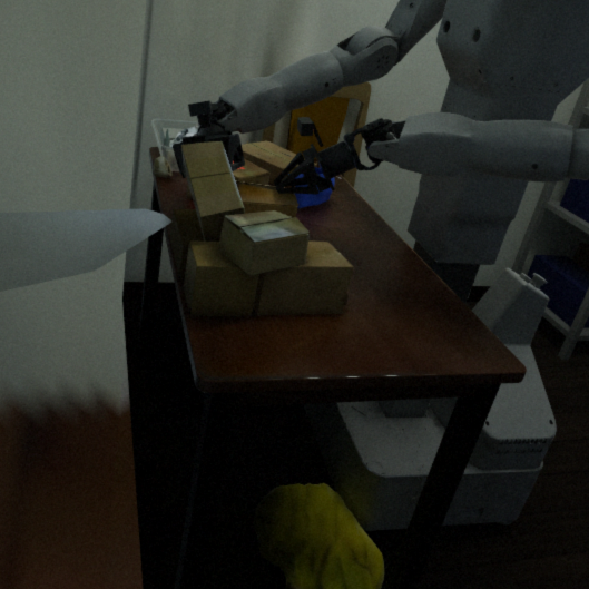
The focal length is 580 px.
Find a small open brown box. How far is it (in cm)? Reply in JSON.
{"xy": [245, 244], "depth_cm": 90.1}
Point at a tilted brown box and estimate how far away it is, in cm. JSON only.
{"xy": [208, 190], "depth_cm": 98.6}
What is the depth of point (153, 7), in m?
1.868
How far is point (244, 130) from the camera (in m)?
1.293
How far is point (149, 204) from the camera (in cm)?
216.0
